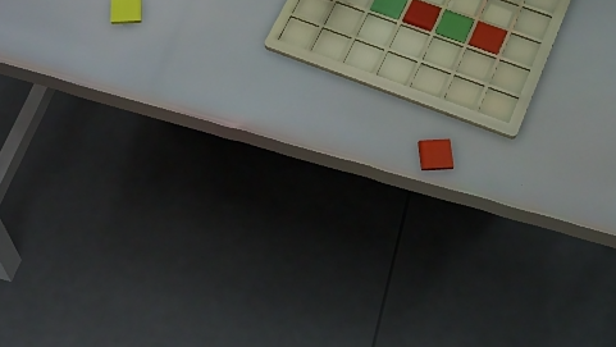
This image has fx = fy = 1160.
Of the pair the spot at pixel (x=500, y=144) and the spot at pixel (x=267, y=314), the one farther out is the spot at pixel (x=267, y=314).
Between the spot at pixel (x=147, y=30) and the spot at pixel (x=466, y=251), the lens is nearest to the spot at pixel (x=147, y=30).
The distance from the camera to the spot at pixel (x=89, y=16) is 97.6 cm.
